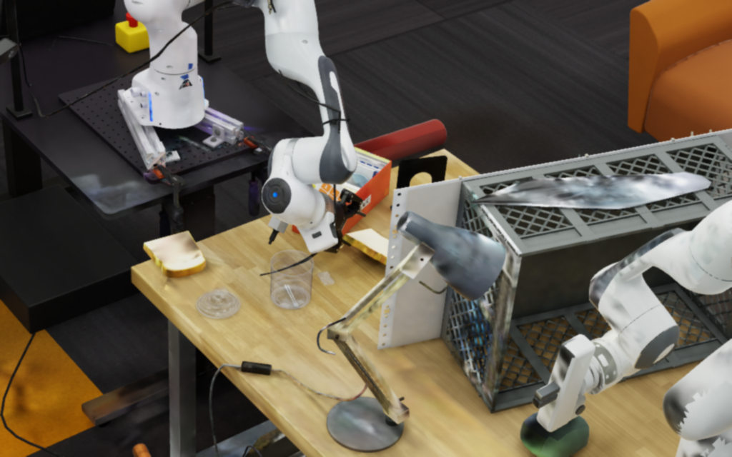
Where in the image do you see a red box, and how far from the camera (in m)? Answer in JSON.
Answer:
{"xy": [382, 179], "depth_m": 3.356}

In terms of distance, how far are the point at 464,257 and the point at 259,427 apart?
129.7 cm

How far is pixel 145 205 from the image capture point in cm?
327.8

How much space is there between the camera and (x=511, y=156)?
16.206ft

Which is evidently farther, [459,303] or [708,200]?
[459,303]

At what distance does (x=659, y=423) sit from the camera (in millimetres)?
2832

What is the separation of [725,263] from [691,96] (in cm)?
238.1

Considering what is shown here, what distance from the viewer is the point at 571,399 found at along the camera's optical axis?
252.3cm

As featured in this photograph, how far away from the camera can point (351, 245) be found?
324.4 cm

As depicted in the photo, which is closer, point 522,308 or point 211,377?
point 522,308

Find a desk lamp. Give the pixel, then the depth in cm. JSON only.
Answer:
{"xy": [466, 250], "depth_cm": 247.1}

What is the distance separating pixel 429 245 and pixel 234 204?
7.172 feet

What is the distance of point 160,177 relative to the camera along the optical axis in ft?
10.906

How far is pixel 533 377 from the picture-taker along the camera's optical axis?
291.7cm

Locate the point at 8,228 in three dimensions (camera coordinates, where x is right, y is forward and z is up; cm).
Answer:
(-105.4, 423.8, 0.1)

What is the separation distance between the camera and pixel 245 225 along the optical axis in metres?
3.279

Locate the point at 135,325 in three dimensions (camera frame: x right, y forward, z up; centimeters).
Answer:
(-65.3, 406.9, -27.6)

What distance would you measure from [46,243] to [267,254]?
4.021ft

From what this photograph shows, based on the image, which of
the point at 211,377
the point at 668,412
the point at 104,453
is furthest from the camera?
the point at 211,377
